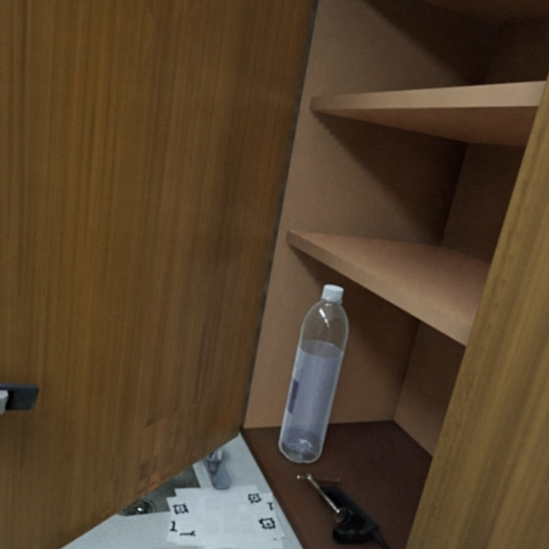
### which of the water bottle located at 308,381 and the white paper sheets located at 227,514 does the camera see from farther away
white paper sheets

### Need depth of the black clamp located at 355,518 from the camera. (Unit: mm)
668

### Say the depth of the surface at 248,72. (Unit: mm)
639

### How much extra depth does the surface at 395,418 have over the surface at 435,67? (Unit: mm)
188

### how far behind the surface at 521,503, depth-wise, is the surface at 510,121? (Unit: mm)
171

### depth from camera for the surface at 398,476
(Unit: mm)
821

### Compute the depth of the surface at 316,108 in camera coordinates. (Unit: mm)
735

